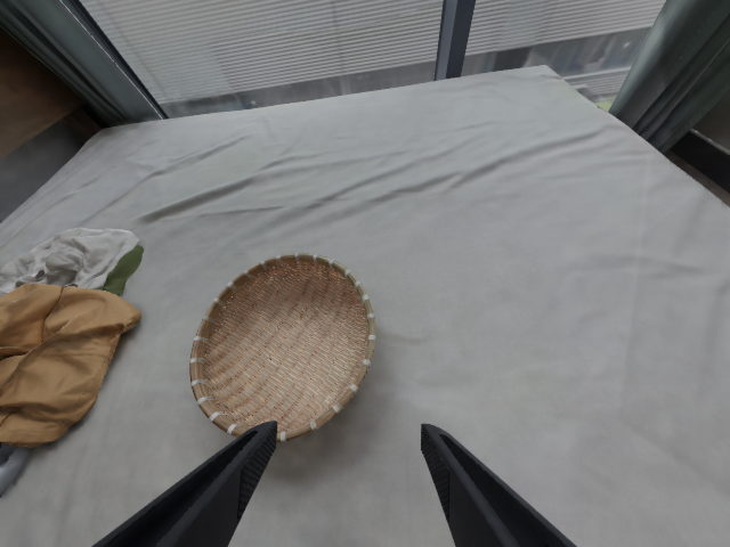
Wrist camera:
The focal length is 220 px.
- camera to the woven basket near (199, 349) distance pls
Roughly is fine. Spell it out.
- thirty-three centimetres
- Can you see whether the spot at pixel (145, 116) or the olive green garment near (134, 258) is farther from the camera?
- the spot at pixel (145, 116)
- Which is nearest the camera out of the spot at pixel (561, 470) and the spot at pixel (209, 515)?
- the spot at pixel (209, 515)
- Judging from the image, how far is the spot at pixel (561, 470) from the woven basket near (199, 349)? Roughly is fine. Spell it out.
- fifty-two centimetres
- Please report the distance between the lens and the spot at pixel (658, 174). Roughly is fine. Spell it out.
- fifty-two centimetres
